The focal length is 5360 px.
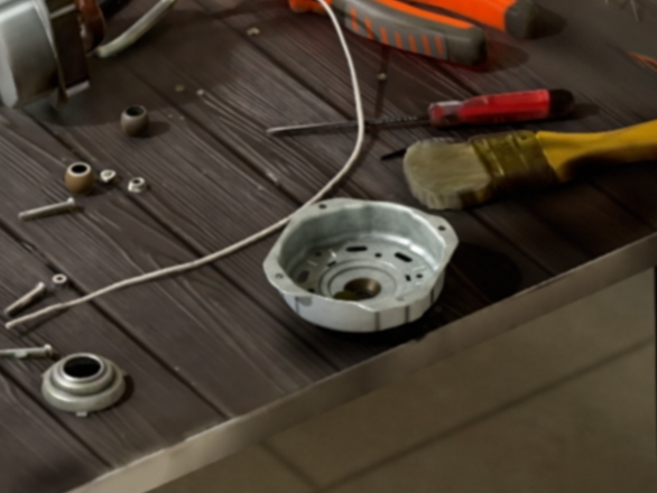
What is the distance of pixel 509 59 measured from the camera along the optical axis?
2.933 m

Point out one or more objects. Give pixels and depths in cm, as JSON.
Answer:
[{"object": "grey motor end cover", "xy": [344, 226], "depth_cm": 277.9}, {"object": "silver motor", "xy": [36, 20], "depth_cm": 284.9}, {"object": "red screwdriver", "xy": [558, 102], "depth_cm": 287.6}]

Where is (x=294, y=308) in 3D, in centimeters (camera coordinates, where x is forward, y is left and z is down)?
(272.7, 1.7, 3.2)

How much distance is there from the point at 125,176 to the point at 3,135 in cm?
7.9

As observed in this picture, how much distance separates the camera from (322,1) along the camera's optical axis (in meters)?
2.933

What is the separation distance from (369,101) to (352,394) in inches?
9.60

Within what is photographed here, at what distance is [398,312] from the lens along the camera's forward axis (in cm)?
271.2

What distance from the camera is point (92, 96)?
2915 mm

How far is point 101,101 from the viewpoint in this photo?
114.60 inches

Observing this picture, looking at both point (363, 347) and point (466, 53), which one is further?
point (466, 53)

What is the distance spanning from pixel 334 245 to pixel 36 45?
20.5 cm

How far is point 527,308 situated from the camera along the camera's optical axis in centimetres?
276.2

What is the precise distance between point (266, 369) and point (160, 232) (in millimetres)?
135

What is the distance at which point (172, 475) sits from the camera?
2.665 metres

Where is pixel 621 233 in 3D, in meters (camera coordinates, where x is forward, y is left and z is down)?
(2.795, -0.153, -0.007)

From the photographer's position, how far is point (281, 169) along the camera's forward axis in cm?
285.2

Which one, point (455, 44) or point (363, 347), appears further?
point (455, 44)
